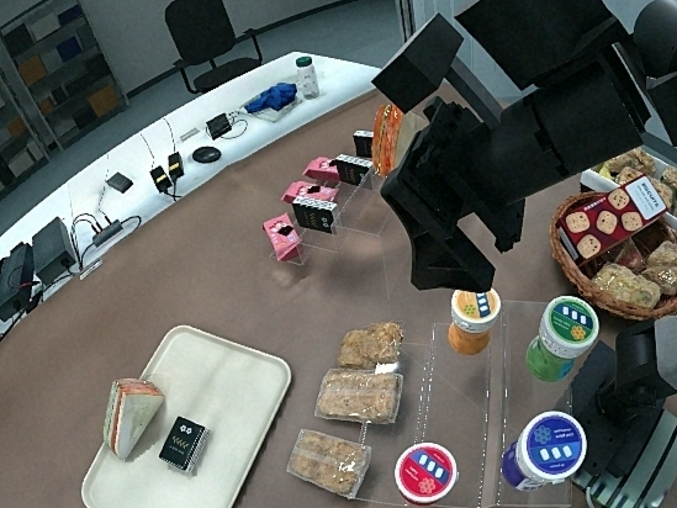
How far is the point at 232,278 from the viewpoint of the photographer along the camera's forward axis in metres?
0.72

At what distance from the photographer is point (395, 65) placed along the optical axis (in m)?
0.17

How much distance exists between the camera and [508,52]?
0.16 m

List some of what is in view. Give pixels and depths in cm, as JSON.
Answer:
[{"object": "white tray", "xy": [234, 375], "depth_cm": 57.4}, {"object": "wrapped snack", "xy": [353, 398], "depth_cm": 47.7}, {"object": "blue gum bottle", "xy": [509, 462], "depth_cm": 27.2}]

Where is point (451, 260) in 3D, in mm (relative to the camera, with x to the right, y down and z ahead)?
(78, 4, 255)

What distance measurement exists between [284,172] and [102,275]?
1.709 ft

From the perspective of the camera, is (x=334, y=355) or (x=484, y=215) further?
(x=334, y=355)

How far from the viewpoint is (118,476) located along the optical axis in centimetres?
47.1

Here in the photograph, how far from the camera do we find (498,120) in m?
0.20

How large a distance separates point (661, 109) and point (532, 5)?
7.7cm

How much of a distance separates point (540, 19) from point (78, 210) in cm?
136.0

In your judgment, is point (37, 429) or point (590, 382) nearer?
point (590, 382)

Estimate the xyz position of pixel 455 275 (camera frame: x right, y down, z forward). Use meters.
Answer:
(0.086, 0.015, 0.272)

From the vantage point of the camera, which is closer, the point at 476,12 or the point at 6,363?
the point at 476,12

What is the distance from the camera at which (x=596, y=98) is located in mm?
153

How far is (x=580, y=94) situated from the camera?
16.0 cm

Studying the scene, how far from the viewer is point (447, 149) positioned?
0.726 ft

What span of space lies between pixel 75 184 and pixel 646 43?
5.327 ft
